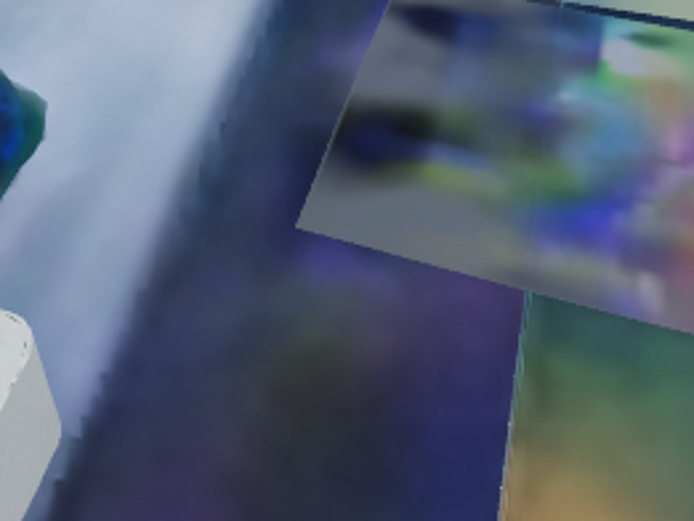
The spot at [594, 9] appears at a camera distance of 78.1 centimeters.
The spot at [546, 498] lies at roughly 50.4 centimeters from the camera.
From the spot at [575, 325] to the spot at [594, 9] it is 31.8 centimeters.
